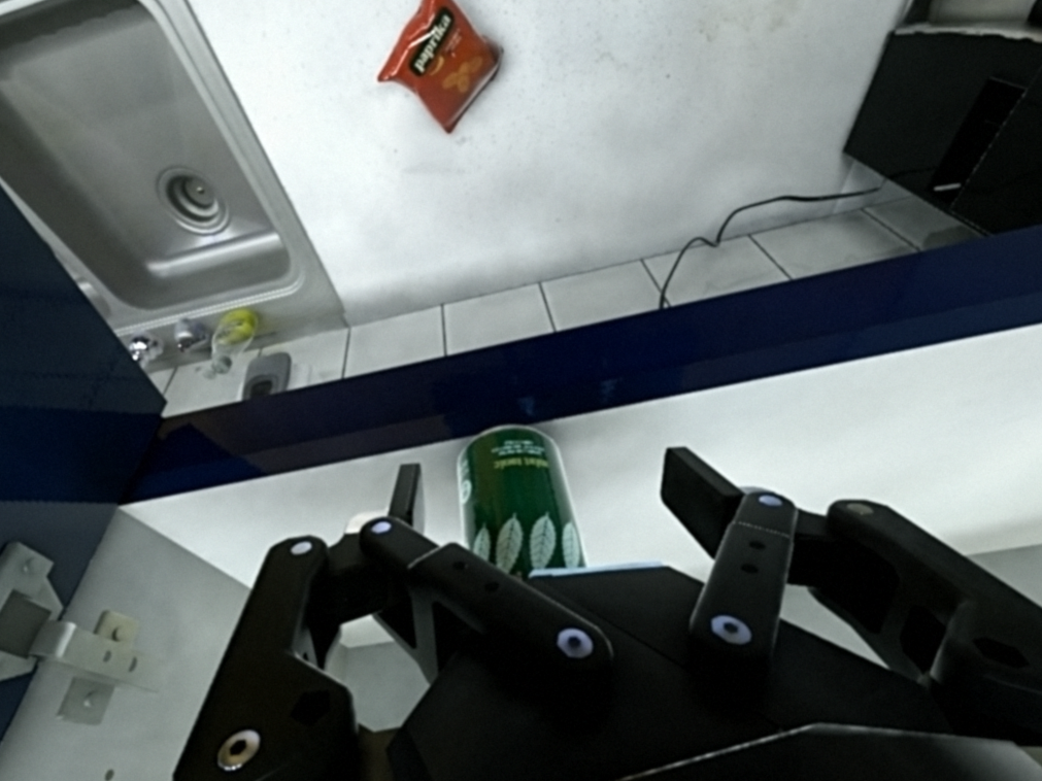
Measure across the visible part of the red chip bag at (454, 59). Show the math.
Real span ≈ 13.4 cm
Edges: (406, 24), (487, 84)
Span in the image = sqrt((487 - 406)^2 + (84 - 24)^2) = 101 px
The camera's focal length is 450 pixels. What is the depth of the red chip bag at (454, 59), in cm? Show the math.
Depth = focal length * real span / span in the image = 450 * 13.4 / 101 = 59.7 cm
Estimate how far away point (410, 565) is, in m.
0.096
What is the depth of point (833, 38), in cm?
64.2
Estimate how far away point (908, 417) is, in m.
0.265
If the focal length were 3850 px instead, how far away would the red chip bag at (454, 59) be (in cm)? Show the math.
Depth = focal length * real span / span in the image = 3850 * 13.4 / 101 = 510.8 cm
